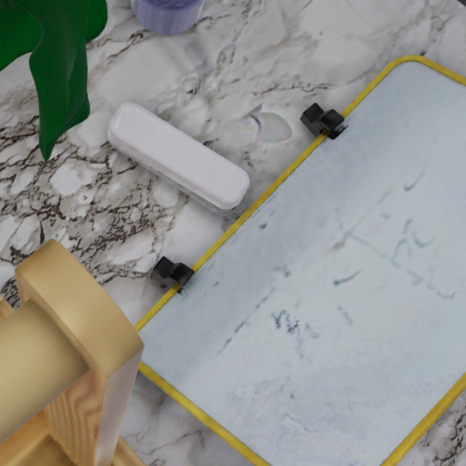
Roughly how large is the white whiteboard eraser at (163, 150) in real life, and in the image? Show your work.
True size ≈ 10.7 cm
Edges: (111, 117), (241, 199)
Size in pixels = √((241 - 111)² + (199 - 117)²) = 154 px
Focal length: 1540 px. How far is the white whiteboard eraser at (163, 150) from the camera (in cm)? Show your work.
Depth = focal length × true size / size in pixels = 1540 × 10.7 / 154 = 107.0 cm
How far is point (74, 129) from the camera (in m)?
1.101
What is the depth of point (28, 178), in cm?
109.2
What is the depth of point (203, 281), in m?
1.045
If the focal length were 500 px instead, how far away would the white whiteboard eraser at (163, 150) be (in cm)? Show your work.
Depth = focal length × true size / size in pixels = 500 × 10.7 / 154 = 34.7 cm
